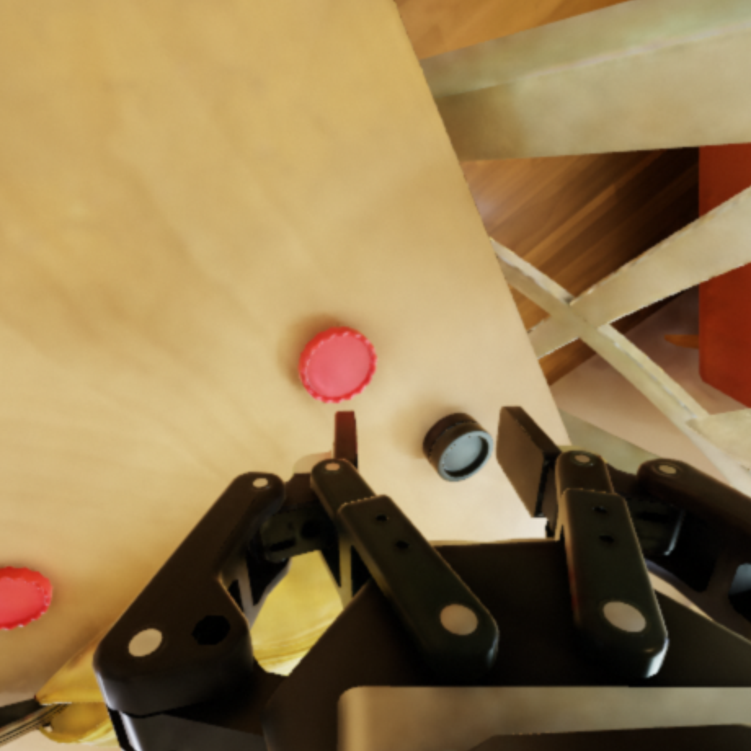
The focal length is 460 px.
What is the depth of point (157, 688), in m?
0.069
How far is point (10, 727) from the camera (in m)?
0.191
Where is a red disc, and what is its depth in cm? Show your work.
Location: (342, 361)
Opposite edges: (309, 393), (365, 337)
Apparent size = √((365 − 309)² + (393 − 337)²) = 79 px
Physical size ≈ 3.1 cm
Distance = focal length × physical size ÷ apparent size = 460 × 3.1 ÷ 79 = 18.1 cm
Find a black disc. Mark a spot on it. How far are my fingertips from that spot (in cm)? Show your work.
Where the fingertips would meet: pixel (425, 429), depth ≈ 17.0 cm
Black disc: pixel (469, 439), depth ≈ 22.4 cm
Ahead = object depth − fingertip depth = 22.4 − 17.0 = 5.4 cm
Right of the fingertips ≈ 3.1 cm
Down from the fingertips ≈ 0.8 cm
Distance = √(ahead² + right² + down²) = √(5.4² + 3.1² + 0.8²) = 6.3 cm
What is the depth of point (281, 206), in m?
0.149
